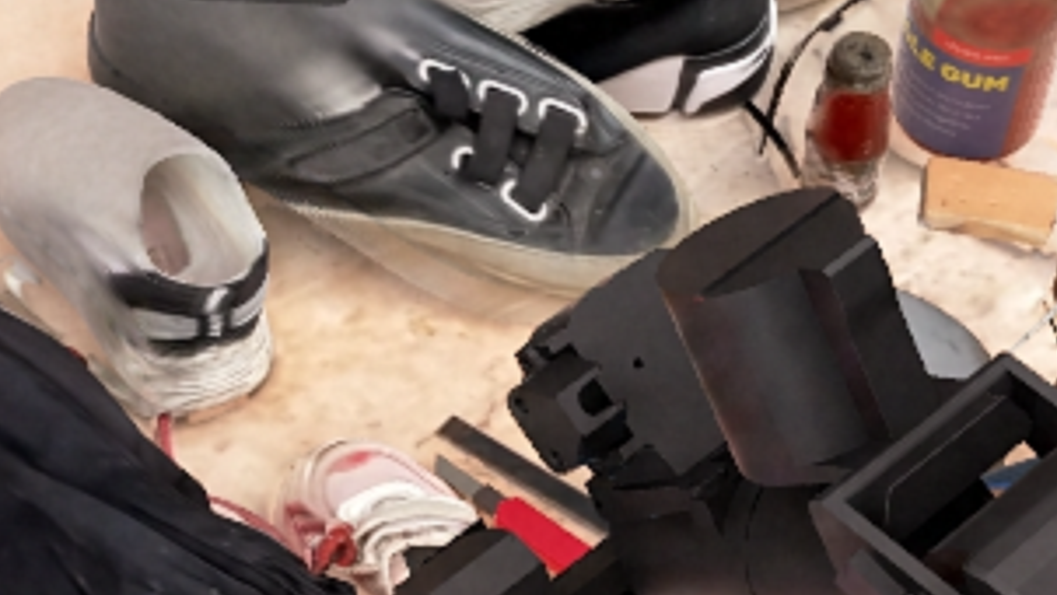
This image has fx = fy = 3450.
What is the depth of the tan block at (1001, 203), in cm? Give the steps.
Physical size: about 6.2 cm
Edges: (921, 190), (1056, 212)
Size in the image = sqrt((1056 - 921)^2 + (212 - 190)^2) = 137 px
Distance = focal length * physical size / size in the image = 3450 * 6.2 / 137 = 156.1 cm
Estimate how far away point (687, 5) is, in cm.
153.2
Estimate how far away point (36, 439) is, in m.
1.341
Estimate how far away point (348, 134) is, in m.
1.491
